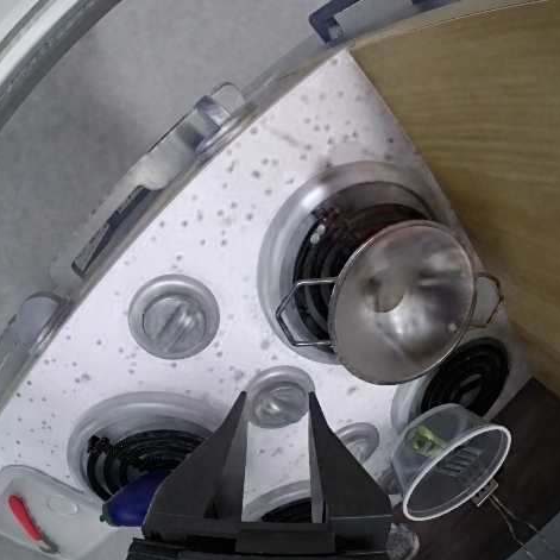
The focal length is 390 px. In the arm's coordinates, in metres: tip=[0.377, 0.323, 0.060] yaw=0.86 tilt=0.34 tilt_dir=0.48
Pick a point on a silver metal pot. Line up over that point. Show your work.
Silver metal pot: at (413, 289)
Spot straight below the gripper: (249, 335)
Gap right in the image ≈ 0.100 m
Gap up in the image ≈ 0.027 m
Image right, in the arm's axes = (cos(yaw), sin(yaw)) = (cos(0.86), sin(0.86)) = (0.652, 0.758)
Image up, in the arm's axes = (-sin(yaw), cos(yaw)) = (-0.758, 0.652)
Move = gap right × image right + gap up × image up = 0.100 × (0.652, 0.758) + 0.027 × (-0.758, 0.652) = (0.045, 0.093) m
New position = tip + move = (0.377, 0.323) + (0.045, 0.093) = (0.422, 0.416) m
Length of the move = √(0.045² + 0.093²) = 0.103 m
Lined up already (within 0.02 m)? 0.103 ≥ 0.02, so no
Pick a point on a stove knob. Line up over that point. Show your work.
Stove knob: at (178, 329)
Spot straight below the gripper: (249, 335)
Gap right in the image ≈ -0.042 m
Gap up in the image ≈ 0.022 m
Image right, in the arm's axes = (cos(yaw), sin(yaw)) = (cos(0.86), sin(0.86)) = (0.652, 0.758)
Image up, in the arm's axes = (-sin(yaw), cos(yaw)) = (-0.758, 0.652)
Move = gap right × image right + gap up × image up = -0.042 × (0.652, 0.758) + 0.022 × (-0.758, 0.652) = (-0.044, -0.017) m
New position = tip + move = (0.377, 0.323) + (-0.044, -0.017) = (0.333, 0.306) m
Length of the move = √((-0.044)² + (-0.017)²) = 0.047 m
Lined up already (within 0.02 m)? 0.047 ≥ 0.02, so no
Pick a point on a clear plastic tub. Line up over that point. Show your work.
Clear plastic tub: at (416, 454)
Spot straight below the gripper: (249, 335)
Gap right in the image ≈ 0.110 m
Gap up in the image ≈ -0.100 m
Image right, in the arm's axes = (cos(yaw), sin(yaw)) = (cos(0.86), sin(0.86)) = (0.652, 0.758)
Image up, in the arm's axes = (-sin(yaw), cos(yaw)) = (-0.758, 0.652)
Move = gap right × image right + gap up × image up = 0.110 × (0.652, 0.758) + (-0.100) × (-0.758, 0.652) = (0.148, 0.018) m
New position = tip + move = (0.377, 0.323) + (0.148, 0.018) = (0.525, 0.341) m
Length of the move = √(0.148² + 0.018²) = 0.149 m
Lined up already (within 0.02 m)? 0.149 ≥ 0.02, so no
